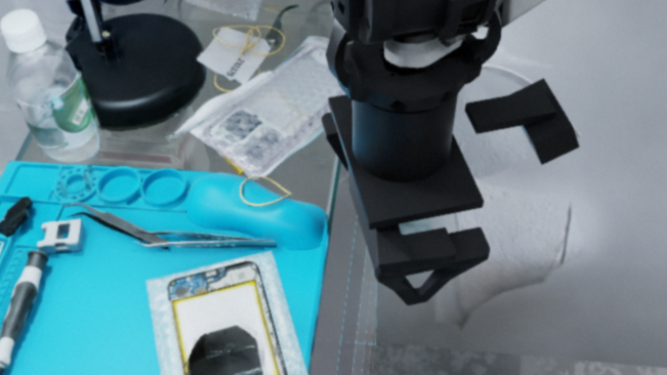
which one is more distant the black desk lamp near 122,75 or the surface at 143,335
black desk lamp near 122,75
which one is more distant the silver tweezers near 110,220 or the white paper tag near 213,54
white paper tag
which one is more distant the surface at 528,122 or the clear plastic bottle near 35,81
clear plastic bottle near 35,81
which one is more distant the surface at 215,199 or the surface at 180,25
surface at 180,25
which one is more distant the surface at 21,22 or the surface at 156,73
surface at 156,73
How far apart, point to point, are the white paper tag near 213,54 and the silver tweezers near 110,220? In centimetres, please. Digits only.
22.9
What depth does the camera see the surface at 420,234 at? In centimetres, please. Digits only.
43.3
